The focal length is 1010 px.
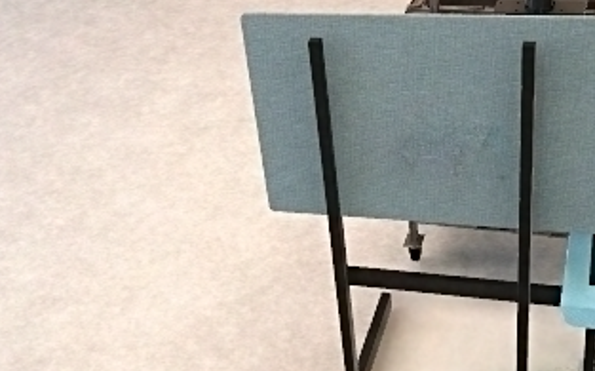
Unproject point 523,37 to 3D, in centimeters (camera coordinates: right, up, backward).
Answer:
(37.7, 24.7, -168.6)

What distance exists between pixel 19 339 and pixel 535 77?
1.62m

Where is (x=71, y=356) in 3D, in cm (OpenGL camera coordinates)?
(-58.8, -44.5, -260.2)

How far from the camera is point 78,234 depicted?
3.07m

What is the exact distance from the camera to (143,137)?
11.584 ft

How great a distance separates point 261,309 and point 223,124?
1038 mm

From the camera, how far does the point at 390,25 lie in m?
1.74

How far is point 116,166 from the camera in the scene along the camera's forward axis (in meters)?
3.39

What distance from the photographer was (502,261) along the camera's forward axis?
2734 millimetres

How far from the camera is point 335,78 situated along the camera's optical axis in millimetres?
1830

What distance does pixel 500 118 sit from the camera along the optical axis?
5.849ft

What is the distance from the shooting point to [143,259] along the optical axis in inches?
115.14

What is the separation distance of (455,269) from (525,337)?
72.0 centimetres

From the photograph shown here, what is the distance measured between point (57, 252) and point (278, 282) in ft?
2.33

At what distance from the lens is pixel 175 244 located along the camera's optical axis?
2971 millimetres

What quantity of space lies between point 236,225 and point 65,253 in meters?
0.52

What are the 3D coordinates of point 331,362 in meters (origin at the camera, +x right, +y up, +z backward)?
(0.084, -0.438, -2.477)
